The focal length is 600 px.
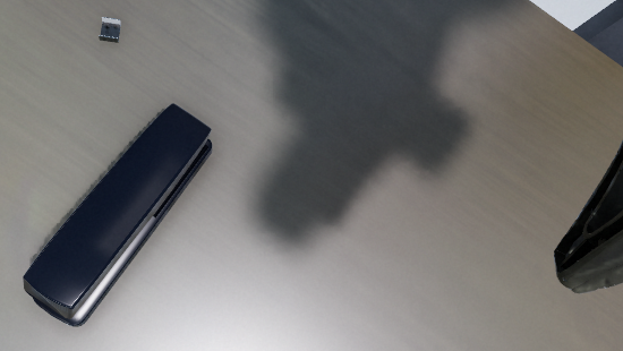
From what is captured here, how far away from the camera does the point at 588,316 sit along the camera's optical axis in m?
0.371

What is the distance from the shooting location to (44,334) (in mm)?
294

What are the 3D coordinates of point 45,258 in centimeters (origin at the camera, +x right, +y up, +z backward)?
(-11.3, -3.5, -24.9)

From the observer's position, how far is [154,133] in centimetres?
29.1

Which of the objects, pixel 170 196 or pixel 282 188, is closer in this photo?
pixel 170 196

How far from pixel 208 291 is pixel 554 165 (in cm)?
23.4

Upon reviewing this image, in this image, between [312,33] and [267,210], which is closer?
[267,210]

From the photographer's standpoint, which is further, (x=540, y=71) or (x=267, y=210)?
(x=540, y=71)

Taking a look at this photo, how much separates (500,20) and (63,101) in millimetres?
284

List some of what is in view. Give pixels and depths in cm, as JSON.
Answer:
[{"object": "small u-shaped channel", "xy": [111, 25], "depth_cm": 33.9}]

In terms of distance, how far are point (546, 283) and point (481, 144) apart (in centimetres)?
9.4

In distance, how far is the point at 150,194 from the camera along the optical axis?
0.276 metres

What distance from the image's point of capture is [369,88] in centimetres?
37.1

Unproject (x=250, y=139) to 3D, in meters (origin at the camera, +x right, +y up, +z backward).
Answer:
(-0.035, 0.021, -0.345)

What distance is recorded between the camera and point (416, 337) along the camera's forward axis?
1.119 feet

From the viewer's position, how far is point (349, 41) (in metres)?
0.376

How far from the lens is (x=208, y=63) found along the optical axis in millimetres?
349

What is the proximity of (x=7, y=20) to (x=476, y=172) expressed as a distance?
0.289 meters
